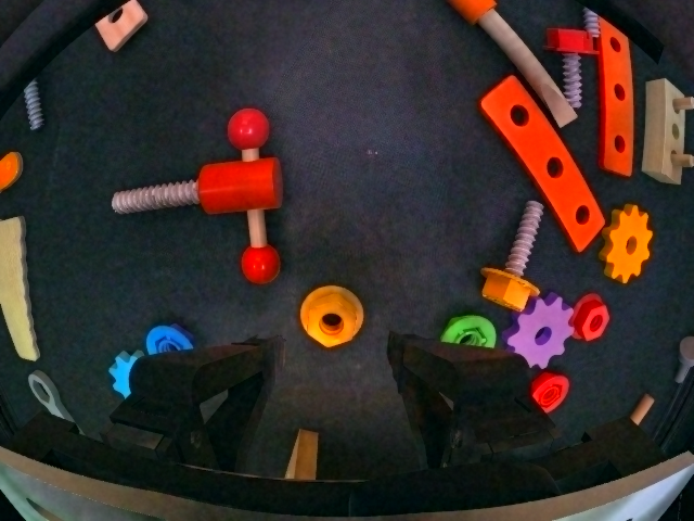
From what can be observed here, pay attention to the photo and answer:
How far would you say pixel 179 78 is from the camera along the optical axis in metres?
0.139

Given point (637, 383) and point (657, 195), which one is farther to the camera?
point (637, 383)

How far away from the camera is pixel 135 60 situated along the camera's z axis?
0.438 feet

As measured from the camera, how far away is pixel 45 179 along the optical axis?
148 millimetres

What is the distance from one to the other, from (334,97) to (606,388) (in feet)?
1.008

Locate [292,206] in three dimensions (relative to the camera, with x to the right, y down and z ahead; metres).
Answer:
(-0.028, -0.027, 0.159)

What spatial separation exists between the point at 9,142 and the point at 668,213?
52.1 centimetres

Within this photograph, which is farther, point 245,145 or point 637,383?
point 637,383

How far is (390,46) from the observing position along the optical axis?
138 mm

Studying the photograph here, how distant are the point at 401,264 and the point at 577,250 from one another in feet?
0.370

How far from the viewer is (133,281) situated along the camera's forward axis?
0.551ft

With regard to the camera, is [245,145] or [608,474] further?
[245,145]

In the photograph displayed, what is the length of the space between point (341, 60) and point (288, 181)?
0.224ft

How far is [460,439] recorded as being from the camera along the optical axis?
6.1 centimetres

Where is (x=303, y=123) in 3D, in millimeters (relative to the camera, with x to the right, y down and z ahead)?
(-22, -68, 149)

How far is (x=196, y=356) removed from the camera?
0.081 metres

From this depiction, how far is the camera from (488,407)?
6.4cm
